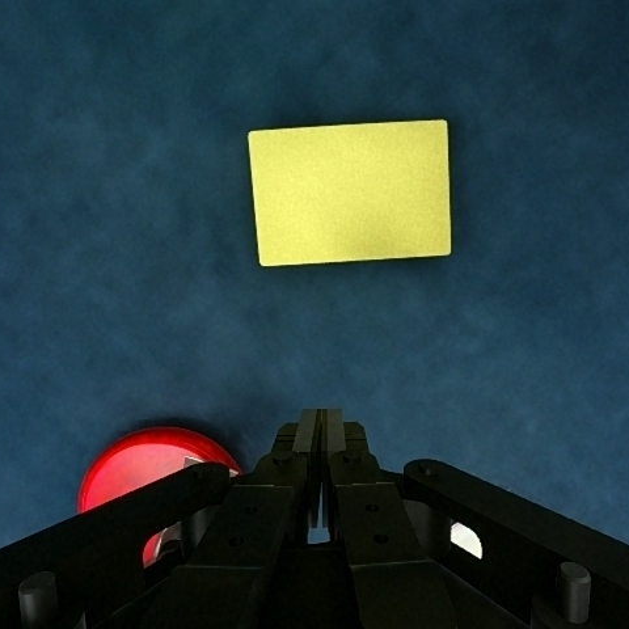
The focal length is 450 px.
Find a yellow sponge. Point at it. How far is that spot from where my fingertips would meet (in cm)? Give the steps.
Where the fingertips would meet: pixel (322, 443), depth ≈ 15.2 cm
Yellow sponge: pixel (389, 168), depth ≈ 22.3 cm
Forward = object depth - fingertip depth = 22.3 - 15.2 = 7.1 cm
Right of the fingertips ≈ 3.0 cm
Down from the fingertips ≈ -11.5 cm
Distance = √(forward² + right² + down²) = √(7.1² + 3.0² + (-11.5)²) = 13.8 cm
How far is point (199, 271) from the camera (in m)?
0.253
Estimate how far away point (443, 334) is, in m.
0.261
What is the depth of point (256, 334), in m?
0.259
